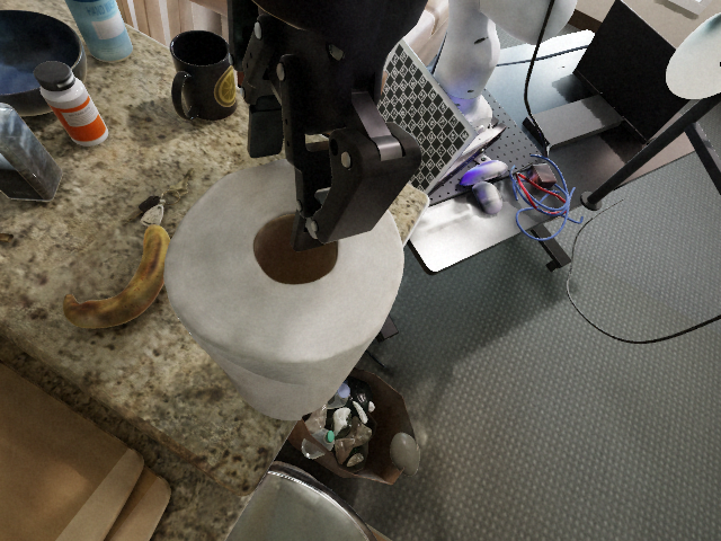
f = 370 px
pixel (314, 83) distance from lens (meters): 0.140
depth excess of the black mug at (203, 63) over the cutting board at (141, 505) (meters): 0.150
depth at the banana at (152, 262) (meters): 0.458
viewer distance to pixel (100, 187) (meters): 0.529
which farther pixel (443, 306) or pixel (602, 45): pixel (443, 306)
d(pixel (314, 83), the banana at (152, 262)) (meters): 0.401
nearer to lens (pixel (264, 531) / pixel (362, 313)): pixel (362, 313)
